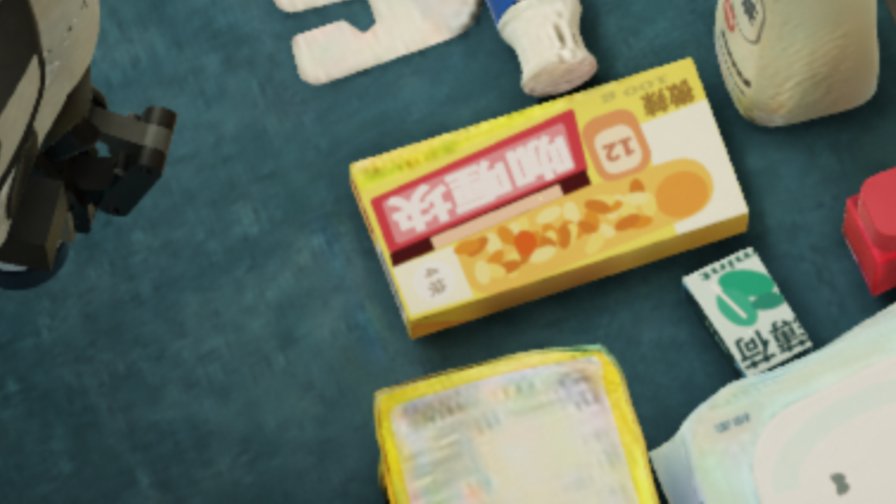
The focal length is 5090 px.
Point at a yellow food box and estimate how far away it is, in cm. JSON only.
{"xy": [571, 167], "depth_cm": 211.6}
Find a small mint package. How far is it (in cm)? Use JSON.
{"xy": [730, 307], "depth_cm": 209.5}
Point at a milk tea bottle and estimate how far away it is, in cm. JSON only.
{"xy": [804, 15], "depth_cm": 205.9}
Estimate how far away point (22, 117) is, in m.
1.70
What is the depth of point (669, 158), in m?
2.12
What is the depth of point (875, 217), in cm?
207.3
